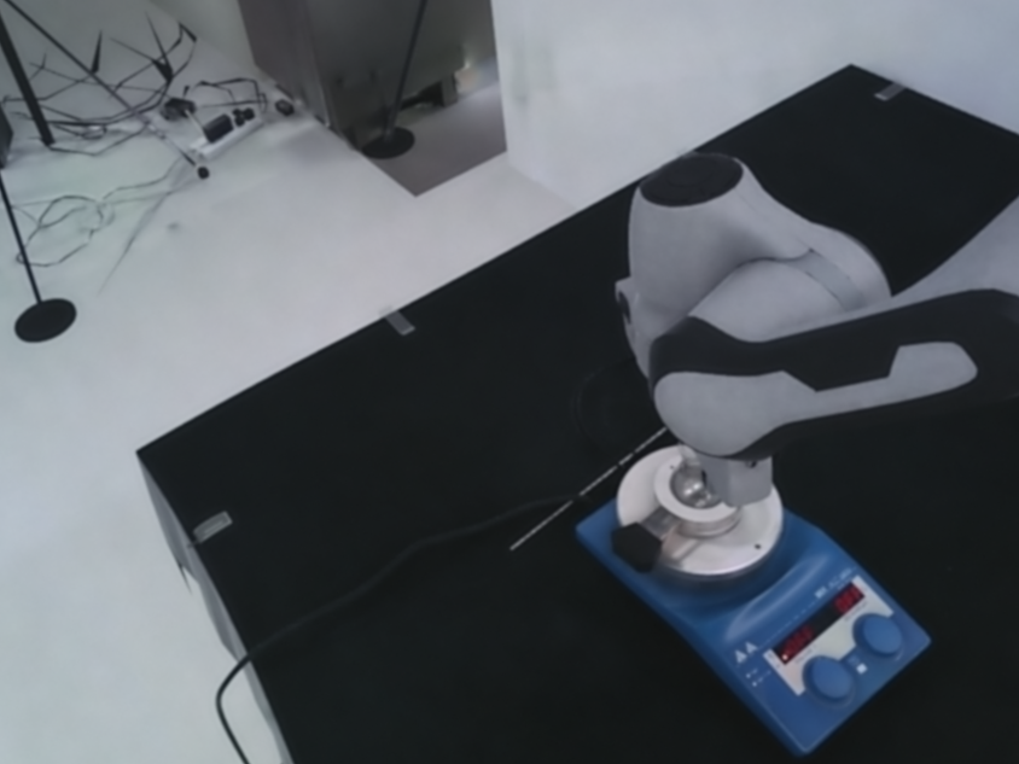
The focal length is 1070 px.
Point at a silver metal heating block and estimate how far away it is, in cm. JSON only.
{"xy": [709, 535], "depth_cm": 93.5}
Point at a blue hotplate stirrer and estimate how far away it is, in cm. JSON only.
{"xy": [845, 641], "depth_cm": 90.4}
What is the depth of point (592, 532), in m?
1.012
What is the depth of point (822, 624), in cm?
91.1
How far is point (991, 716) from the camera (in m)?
0.879
